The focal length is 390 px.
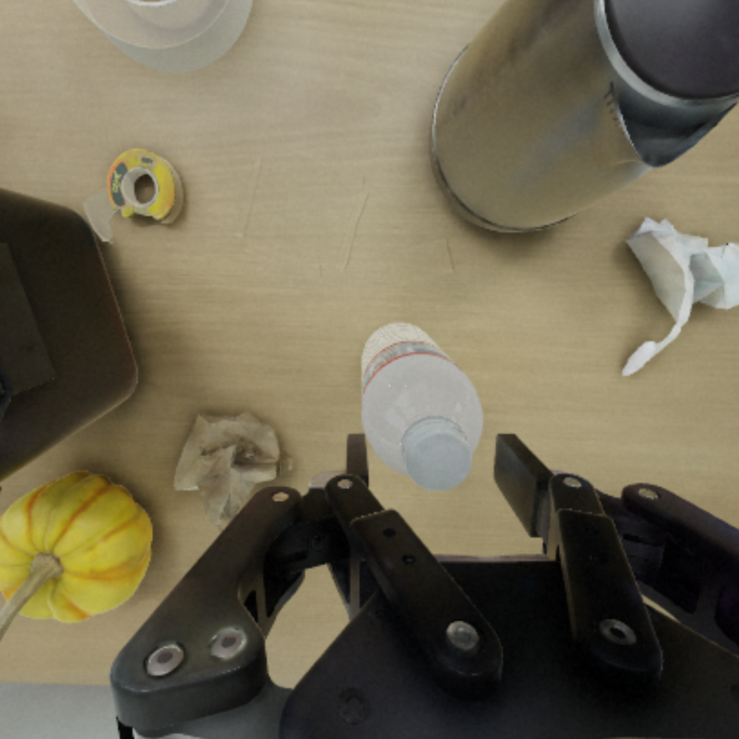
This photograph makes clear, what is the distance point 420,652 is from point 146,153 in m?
0.354

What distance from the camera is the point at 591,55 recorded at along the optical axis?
0.458 feet

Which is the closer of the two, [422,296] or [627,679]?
[627,679]

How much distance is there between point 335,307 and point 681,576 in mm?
276

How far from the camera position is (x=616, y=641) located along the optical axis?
6.6 cm

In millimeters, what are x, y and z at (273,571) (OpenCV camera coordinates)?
(-27, 55, 113)

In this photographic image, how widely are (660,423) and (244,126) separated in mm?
442

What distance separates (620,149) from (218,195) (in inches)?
10.89

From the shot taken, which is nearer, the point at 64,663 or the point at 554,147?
the point at 554,147

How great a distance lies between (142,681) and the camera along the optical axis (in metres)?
0.063

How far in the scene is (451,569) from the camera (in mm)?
89

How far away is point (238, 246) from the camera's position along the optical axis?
0.321 metres

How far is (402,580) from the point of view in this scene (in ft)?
0.254

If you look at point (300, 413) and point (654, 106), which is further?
point (300, 413)

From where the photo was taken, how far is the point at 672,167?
311 millimetres

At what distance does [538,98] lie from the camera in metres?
0.168

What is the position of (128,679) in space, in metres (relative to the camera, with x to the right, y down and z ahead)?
(-0.038, 0.047, 0.063)
